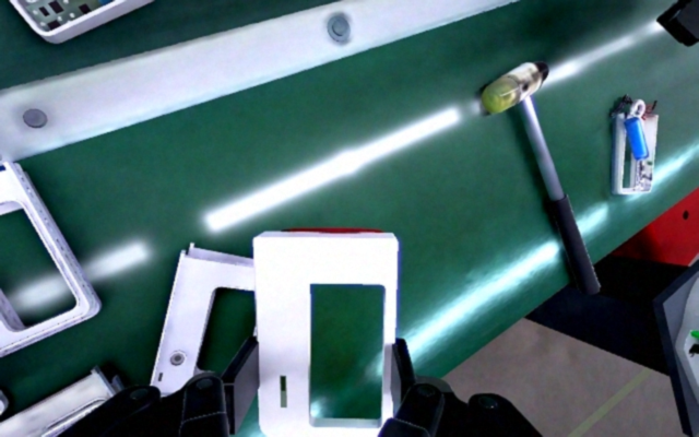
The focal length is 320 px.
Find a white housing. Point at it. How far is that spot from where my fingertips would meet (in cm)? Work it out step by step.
Where the fingertips would meet: pixel (327, 351), depth ≈ 15.8 cm
White housing: pixel (277, 251), depth ≈ 13.8 cm
Forward = object depth − fingertip depth = 13.8 − 15.8 = -2.0 cm
Right of the fingertips ≈ -2.0 cm
Down from the fingertips ≈ -5.1 cm
Straight-line distance = √(forward² + right² + down²) = √((-2.0)² + (-2.0)² + (-5.1)²) = 5.8 cm
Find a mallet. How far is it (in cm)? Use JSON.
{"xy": [494, 102], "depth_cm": 30.0}
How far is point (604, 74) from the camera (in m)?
0.381
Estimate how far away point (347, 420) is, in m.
0.153
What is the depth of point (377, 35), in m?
0.273
